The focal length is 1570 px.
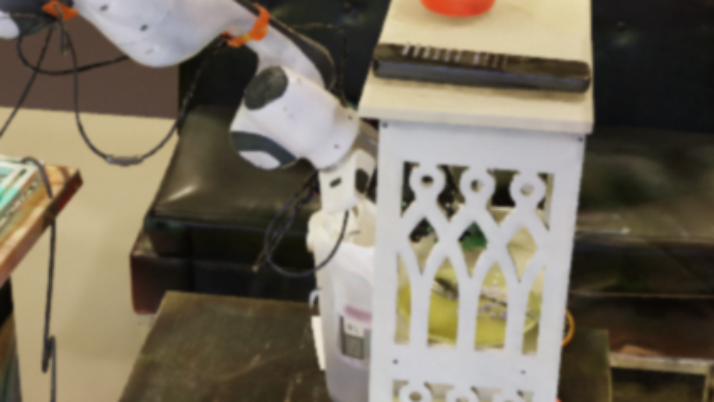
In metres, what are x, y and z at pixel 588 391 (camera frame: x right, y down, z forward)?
(0.384, 0.316, 2.585)

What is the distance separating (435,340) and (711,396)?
1.419m

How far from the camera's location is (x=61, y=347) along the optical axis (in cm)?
337.8

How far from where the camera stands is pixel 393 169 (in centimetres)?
181.1

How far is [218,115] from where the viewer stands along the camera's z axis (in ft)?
11.628

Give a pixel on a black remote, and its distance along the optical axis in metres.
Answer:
(467, 63), 1.820 metres

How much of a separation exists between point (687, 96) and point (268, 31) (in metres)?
1.699

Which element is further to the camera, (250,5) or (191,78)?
(191,78)

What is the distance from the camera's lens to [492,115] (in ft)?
5.752

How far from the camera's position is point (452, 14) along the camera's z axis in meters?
2.018

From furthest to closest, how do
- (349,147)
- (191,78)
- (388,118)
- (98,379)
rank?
1. (191,78)
2. (98,379)
3. (349,147)
4. (388,118)

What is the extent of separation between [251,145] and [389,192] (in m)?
0.270

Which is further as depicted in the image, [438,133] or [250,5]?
[250,5]

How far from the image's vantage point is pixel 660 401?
10.731 ft

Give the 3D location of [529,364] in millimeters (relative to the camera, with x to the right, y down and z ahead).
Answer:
(211, 199, 1906)

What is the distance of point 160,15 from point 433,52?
0.325 m

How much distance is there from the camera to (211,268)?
3.198 meters

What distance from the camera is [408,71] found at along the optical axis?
182.1 cm
